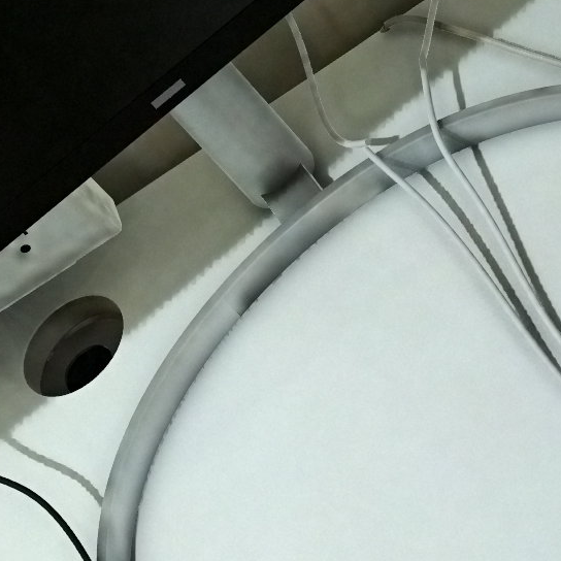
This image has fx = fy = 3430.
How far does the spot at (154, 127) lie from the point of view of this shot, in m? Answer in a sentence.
The camera sees the spot at (154, 127) at a depth of 1.91 m.
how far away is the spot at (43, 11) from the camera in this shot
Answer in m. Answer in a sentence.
The distance from the camera to the spot at (43, 11) is 1.57 m.
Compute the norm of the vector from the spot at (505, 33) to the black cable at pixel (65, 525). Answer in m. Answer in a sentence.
The vector from the spot at (505, 33) to the black cable at pixel (65, 525) has a length of 0.35 m.
